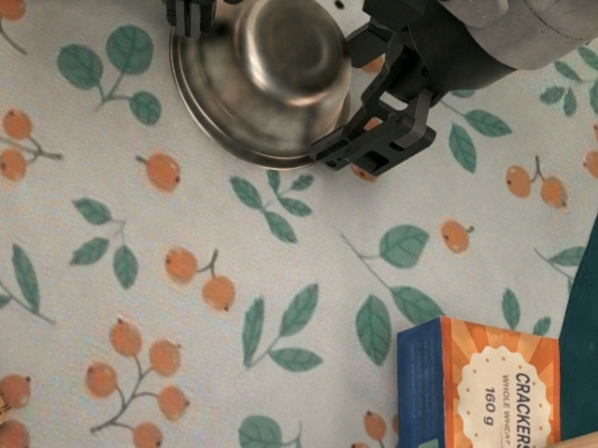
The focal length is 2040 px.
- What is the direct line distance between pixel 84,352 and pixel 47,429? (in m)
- around 0.05m
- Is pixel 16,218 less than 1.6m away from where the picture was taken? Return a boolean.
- true
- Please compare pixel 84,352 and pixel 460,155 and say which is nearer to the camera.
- pixel 84,352
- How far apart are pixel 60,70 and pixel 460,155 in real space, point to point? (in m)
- around 0.29m
